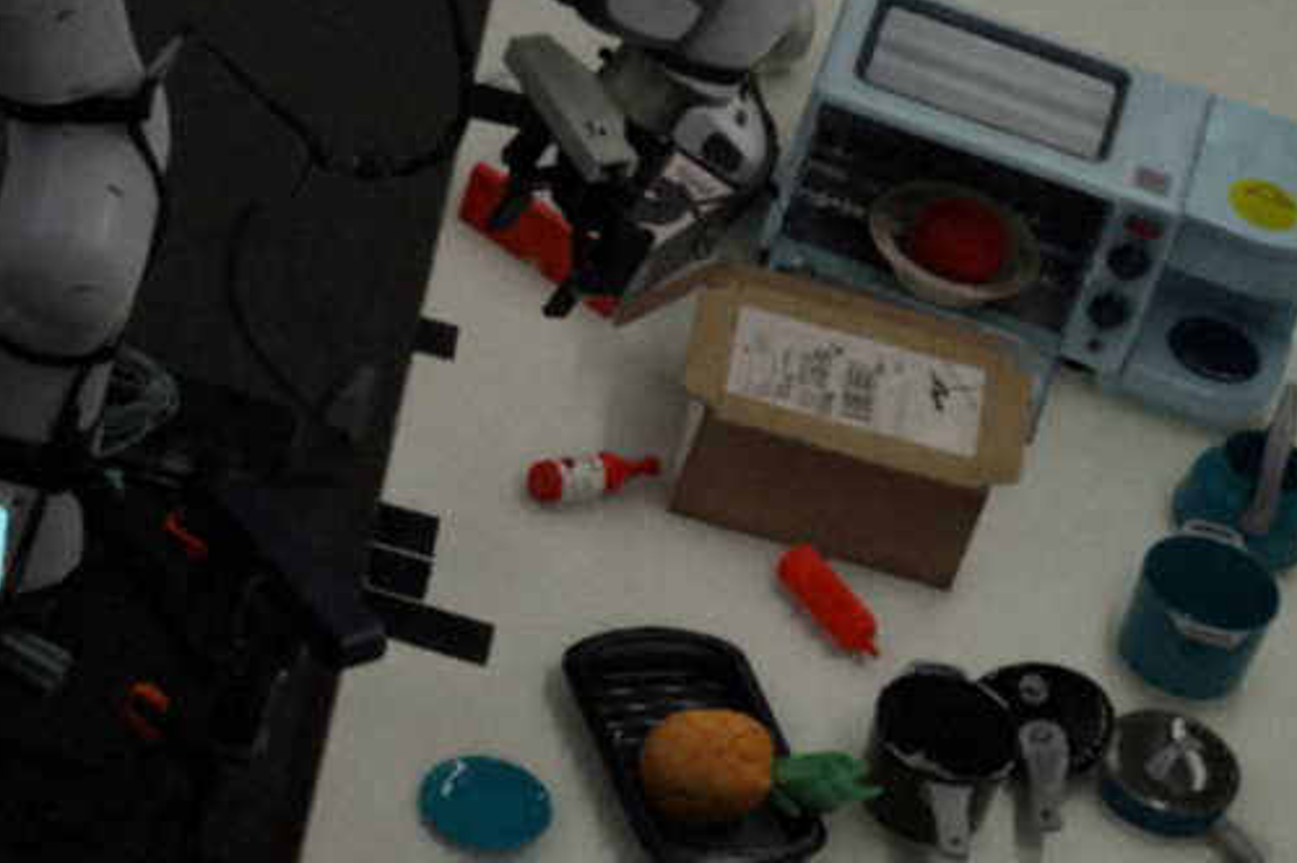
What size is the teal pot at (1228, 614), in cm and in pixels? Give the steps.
Physical size ~ 11.0 cm
Opposite edges: (1135, 582), (1262, 642)
Size in the image = sqrt((1262 - 1135)**2 + (642 - 582)**2) = 140 px
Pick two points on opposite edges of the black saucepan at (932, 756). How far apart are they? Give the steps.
Physical size ~ 13.5 cm
Opposite edges: (895, 834), (970, 678)
Size in the image = sqrt((970 - 895)**2 + (834 - 678)**2) = 173 px
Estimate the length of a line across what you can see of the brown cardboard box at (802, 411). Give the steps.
Physical size ~ 27.8 cm
Opposite edges: (681, 377), (1021, 475)
Size in the image = sqrt((1021 - 681)**2 + (475 - 377)**2) = 354 px
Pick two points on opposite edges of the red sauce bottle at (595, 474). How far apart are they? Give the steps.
Physical size ~ 11.1 cm
Opposite edges: (527, 484), (659, 465)
Size in the image = sqrt((659 - 527)**2 + (484 - 465)**2) = 133 px
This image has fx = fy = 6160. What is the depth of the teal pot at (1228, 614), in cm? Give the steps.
Depth = focal length * physical size / size in the image = 6160 * 11.0 / 140 = 484.0 cm
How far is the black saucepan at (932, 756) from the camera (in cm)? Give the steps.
Depth = focal length * physical size / size in the image = 6160 * 13.5 / 173 = 480.7 cm
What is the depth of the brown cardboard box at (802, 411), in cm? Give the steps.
Depth = focal length * physical size / size in the image = 6160 * 27.8 / 354 = 483.8 cm
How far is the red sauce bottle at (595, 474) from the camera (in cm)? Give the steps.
Depth = focal length * physical size / size in the image = 6160 * 11.1 / 133 = 514.1 cm
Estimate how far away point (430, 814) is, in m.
4.525
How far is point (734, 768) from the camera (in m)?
4.564
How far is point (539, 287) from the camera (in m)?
5.039
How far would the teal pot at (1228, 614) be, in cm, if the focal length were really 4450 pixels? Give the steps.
Depth = focal length * physical size / size in the image = 4450 * 11.0 / 140 = 349.6 cm
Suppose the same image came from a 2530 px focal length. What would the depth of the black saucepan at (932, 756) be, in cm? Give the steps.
Depth = focal length * physical size / size in the image = 2530 * 13.5 / 173 = 197.4 cm
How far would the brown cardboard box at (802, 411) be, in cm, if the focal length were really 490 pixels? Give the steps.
Depth = focal length * physical size / size in the image = 490 * 27.8 / 354 = 38.5 cm
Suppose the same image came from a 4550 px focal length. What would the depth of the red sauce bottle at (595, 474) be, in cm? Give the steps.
Depth = focal length * physical size / size in the image = 4550 * 11.1 / 133 = 379.7 cm
